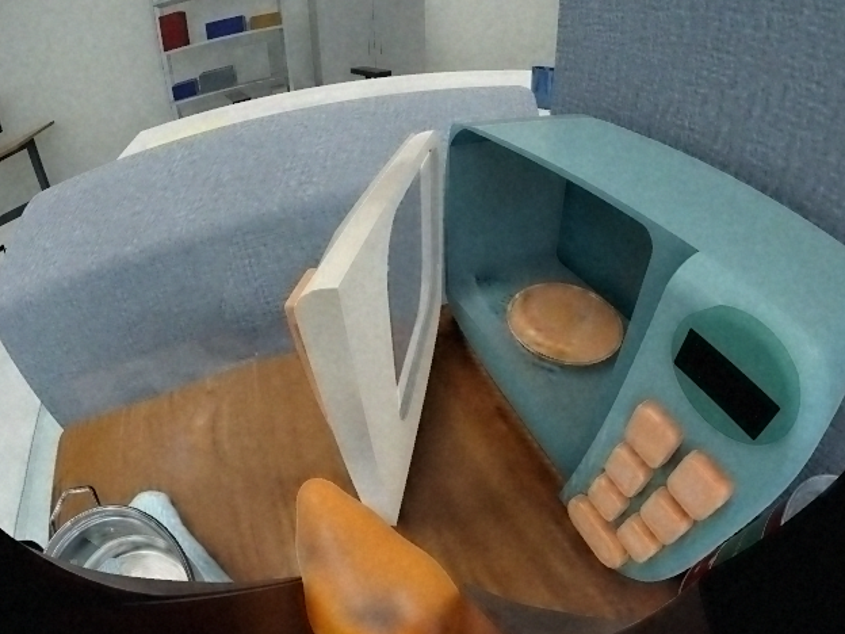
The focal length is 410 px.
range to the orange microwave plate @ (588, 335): 231 mm.
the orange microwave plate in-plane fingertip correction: Right by 102 mm, up by 29 mm.
